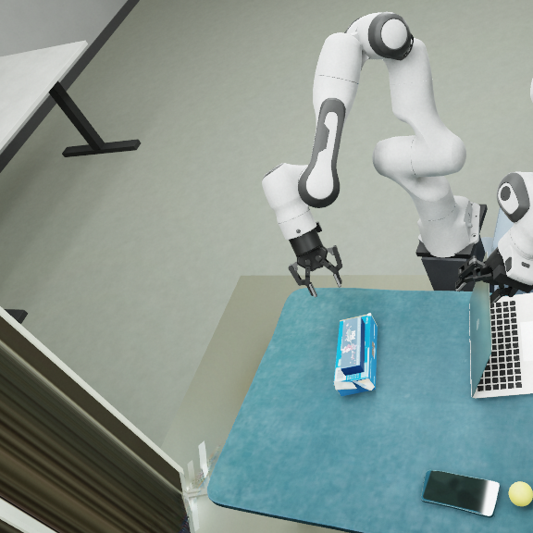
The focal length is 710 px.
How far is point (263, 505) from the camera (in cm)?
175.2
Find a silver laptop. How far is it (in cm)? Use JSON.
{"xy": [502, 332], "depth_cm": 183.4}
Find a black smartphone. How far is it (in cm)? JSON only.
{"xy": [448, 487], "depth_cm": 161.0}
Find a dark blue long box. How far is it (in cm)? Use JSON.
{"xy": [352, 357], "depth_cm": 184.0}
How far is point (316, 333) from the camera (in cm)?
206.4
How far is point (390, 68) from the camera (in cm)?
178.9
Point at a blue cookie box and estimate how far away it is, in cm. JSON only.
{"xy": [342, 384], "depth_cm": 183.4}
